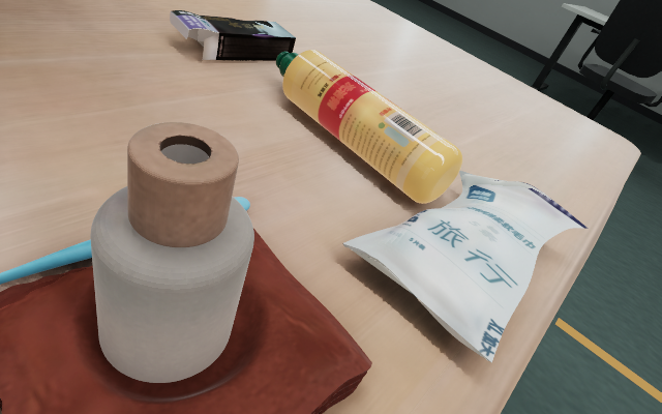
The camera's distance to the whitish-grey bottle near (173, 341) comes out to 16.7cm.
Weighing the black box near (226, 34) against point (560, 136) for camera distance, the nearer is the black box near (226, 34).
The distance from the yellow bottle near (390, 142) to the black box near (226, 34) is 24.7cm.
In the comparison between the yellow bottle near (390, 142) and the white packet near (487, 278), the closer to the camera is the white packet.
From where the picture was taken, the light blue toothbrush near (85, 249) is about 22.4cm away.
